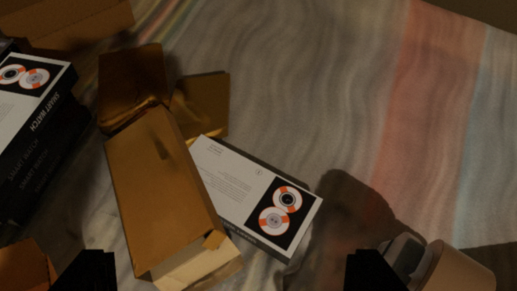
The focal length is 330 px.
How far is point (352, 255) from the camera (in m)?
0.10
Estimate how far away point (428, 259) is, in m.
0.32
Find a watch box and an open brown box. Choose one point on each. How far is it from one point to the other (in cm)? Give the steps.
Watch box: pixel (284, 213), depth ≈ 42.8 cm
Open brown box: pixel (176, 233), depth ≈ 36.7 cm
Gap across the image ≈ 12.8 cm
Depth gap = 42.8 − 36.7 = 6.1 cm
Total distance = √(gap across the image² + depth gap²) = √(12.8² + 6.1²) = 14.2 cm
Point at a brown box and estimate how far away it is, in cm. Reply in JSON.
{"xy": [86, 34], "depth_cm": 63.5}
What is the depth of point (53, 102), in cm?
44.3
